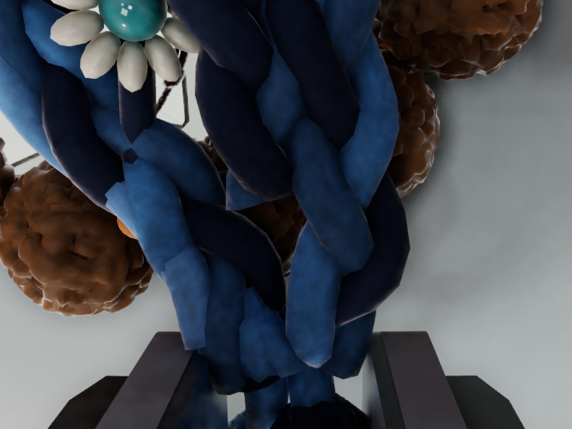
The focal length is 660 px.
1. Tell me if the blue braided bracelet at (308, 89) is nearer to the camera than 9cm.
Yes
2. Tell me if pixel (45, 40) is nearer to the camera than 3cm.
No
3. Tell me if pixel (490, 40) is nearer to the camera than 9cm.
Yes
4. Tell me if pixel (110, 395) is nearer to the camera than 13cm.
Yes
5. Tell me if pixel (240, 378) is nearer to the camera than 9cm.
Yes
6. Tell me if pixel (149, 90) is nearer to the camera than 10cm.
Yes
